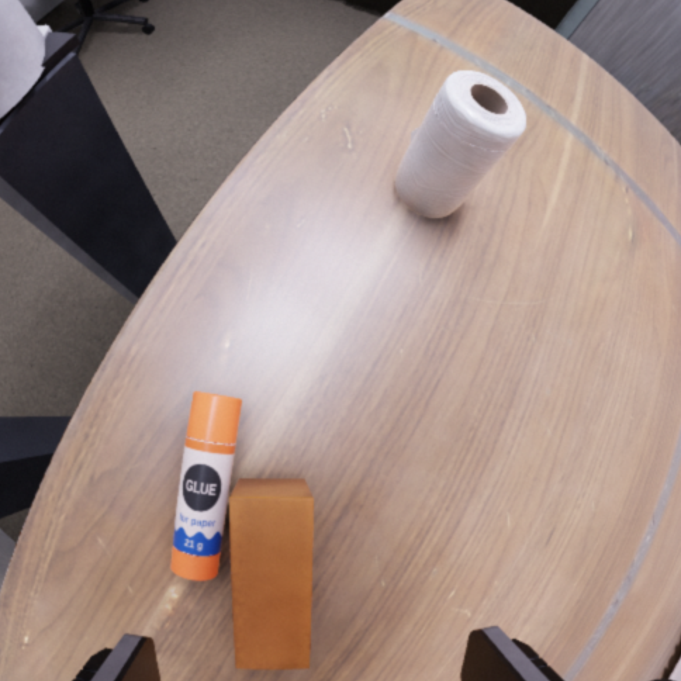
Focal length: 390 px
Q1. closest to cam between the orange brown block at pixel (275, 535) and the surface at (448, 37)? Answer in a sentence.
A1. It looks like the orange brown block at pixel (275, 535) is nearer.

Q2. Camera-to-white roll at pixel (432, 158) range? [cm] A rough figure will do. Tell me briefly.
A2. The depth is 21 cm.

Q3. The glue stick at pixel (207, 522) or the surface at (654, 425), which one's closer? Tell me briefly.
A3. Going with the glue stick at pixel (207, 522).

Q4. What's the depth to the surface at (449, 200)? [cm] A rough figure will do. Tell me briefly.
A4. About 23 cm from the camera.

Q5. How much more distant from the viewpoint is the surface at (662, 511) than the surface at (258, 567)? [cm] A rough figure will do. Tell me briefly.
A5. Around 11 cm deeper.

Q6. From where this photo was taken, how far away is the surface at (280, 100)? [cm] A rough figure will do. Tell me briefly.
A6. It's 126 cm away.

